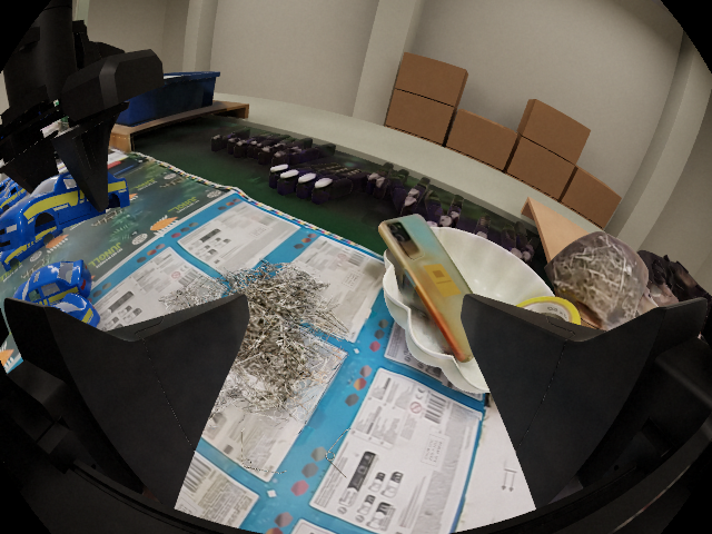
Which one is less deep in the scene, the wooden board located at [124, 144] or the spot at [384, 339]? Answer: The spot at [384, 339]
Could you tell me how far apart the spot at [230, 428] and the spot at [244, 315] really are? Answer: 0.142 m
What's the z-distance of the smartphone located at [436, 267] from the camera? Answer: 0.279 m
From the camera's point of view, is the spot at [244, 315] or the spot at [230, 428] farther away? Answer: The spot at [230, 428]
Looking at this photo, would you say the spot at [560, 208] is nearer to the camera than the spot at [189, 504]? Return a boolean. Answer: False
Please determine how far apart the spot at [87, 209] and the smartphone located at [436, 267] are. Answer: 0.313 m
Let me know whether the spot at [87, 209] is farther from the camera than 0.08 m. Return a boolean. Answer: True
